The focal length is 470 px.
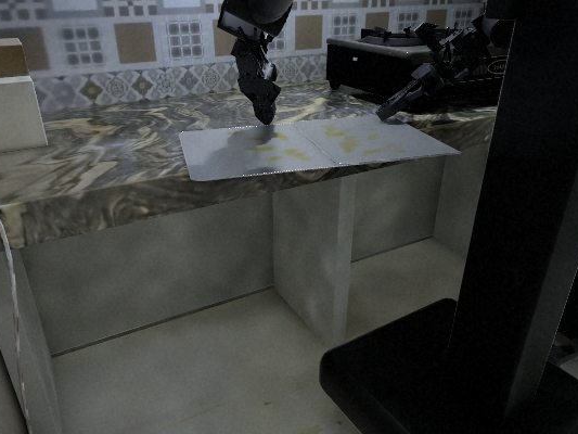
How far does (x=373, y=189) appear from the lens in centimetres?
213.0

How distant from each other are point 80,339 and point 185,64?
3.445ft

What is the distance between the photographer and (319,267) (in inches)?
64.05

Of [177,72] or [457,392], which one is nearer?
[457,392]

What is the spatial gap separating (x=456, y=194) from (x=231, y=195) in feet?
5.100

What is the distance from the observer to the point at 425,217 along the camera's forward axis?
7.841 ft

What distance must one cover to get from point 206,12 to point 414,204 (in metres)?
1.357

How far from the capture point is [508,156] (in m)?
0.937

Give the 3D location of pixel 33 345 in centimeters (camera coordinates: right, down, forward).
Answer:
(-65.2, 32.7, 117.8)

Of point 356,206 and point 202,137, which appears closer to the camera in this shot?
point 202,137

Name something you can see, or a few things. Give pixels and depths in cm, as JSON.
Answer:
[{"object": "flat grey sheet", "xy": [400, 144], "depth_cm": 104.7}, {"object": "brown cardboard box", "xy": [3, 52], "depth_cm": 100.4}]

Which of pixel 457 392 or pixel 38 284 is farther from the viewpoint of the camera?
pixel 38 284

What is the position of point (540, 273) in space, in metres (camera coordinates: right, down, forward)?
(0.501, 0.113, 0.941)

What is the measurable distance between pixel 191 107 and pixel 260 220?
0.633 metres

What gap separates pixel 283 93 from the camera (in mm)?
1555

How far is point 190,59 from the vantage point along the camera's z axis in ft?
4.831

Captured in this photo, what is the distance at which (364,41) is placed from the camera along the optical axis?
4.684ft

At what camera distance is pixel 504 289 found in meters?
1.018
